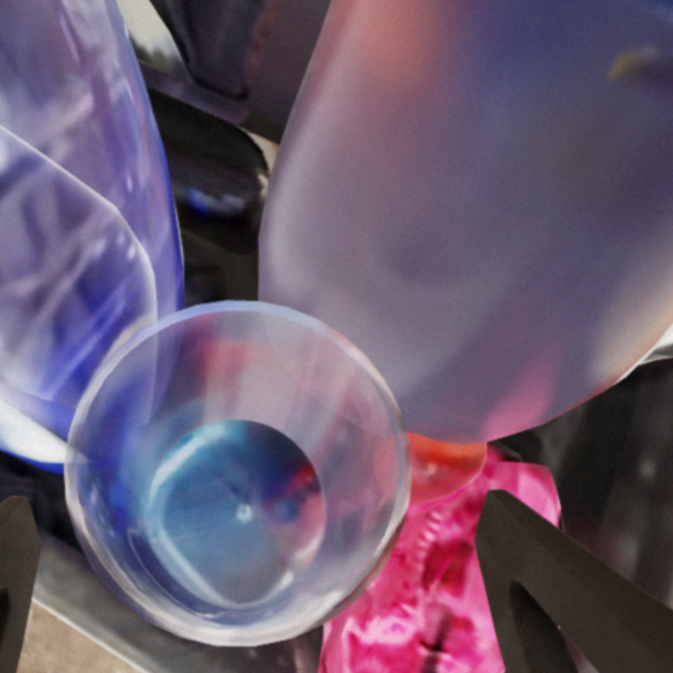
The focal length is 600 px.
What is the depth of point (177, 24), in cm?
26.9
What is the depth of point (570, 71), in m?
0.063
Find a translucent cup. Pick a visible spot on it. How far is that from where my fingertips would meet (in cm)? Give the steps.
Where the fingertips would meet: pixel (257, 516), depth ≈ 10.9 cm
Translucent cup: pixel (199, 420), depth ≈ 18.5 cm
Ahead = object depth - fingertip depth = 18.5 - 10.9 = 7.6 cm
Right of the fingertips ≈ -1.7 cm
Down from the fingertips ≈ -0.8 cm
Distance = √(ahead² + right² + down²) = √(7.6² + (-1.7)² + (-0.8)²) = 7.8 cm
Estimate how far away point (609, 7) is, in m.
0.057
